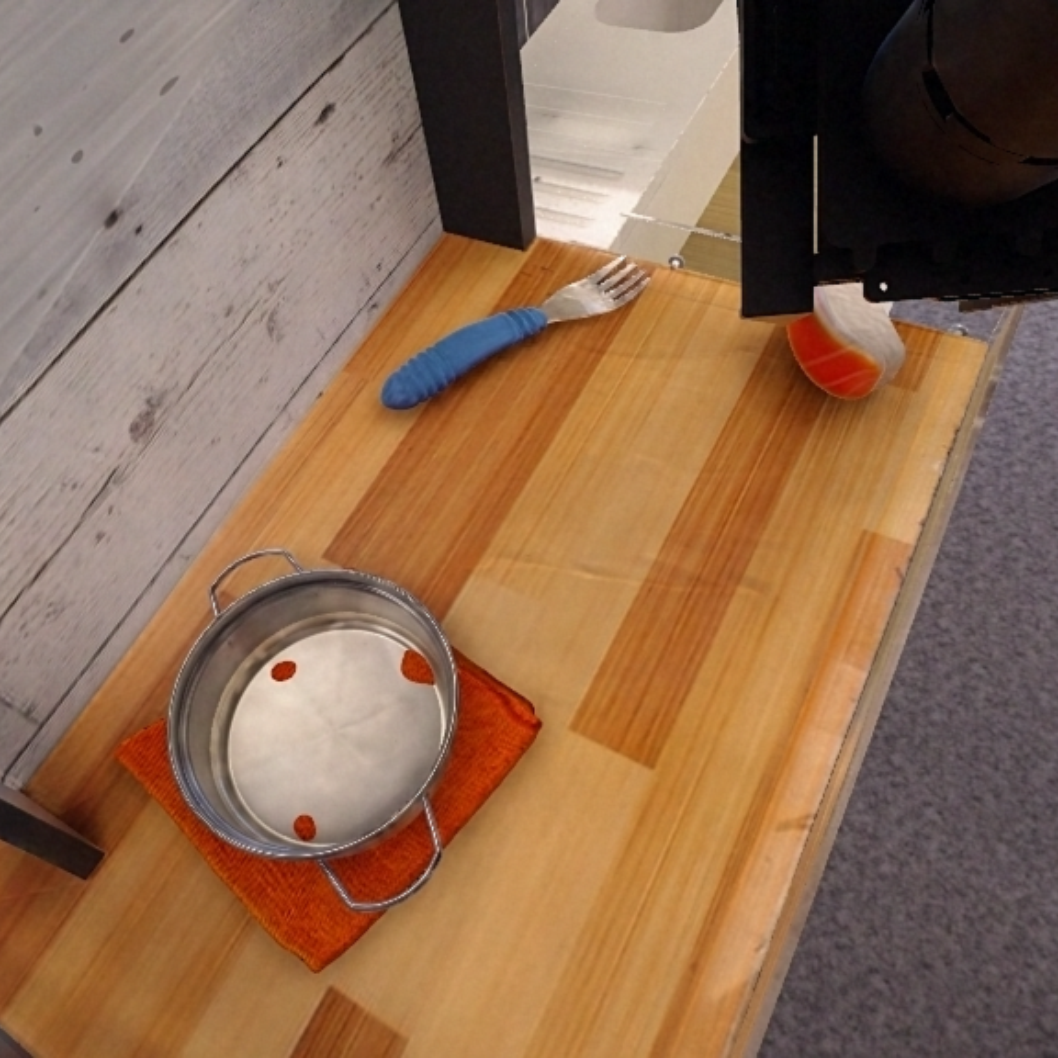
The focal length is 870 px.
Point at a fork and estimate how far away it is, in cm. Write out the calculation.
Location: (454, 353)
Edge pixels: (380, 395), (626, 276)
Size in the image = sqrt((626 - 380)^2 + (395 - 276)^2) = 273 px
Real size ≈ 12.9 cm
Depth = focal length * real size / size in the image = 870 * 12.9 / 273 = 41.1 cm
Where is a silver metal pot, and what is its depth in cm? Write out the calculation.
Location: (226, 739)
Edge pixels: (282, 861), (363, 573)
Size in the image = sqrt((363 - 282)^2 + (861 - 573)^2) = 299 px
Real size ≈ 9.9 cm
Depth = focal length * real size / size in the image = 870 * 9.9 / 299 = 28.8 cm
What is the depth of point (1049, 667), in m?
0.85
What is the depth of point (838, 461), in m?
0.33
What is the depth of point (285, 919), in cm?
27.7
